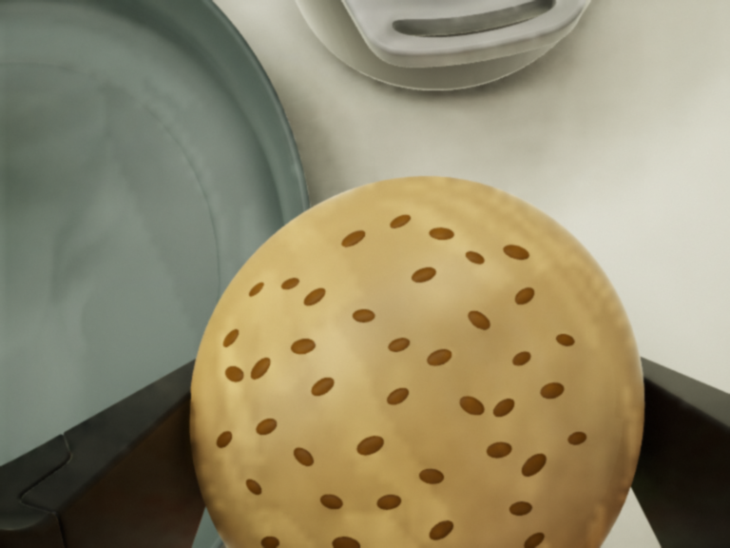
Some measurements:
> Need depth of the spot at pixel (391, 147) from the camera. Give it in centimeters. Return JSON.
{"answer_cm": 21.5}
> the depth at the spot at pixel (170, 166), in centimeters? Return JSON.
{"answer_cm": 21.8}
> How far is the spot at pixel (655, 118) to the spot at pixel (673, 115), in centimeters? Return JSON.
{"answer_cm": 0.6}
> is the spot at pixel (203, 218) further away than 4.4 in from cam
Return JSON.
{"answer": true}
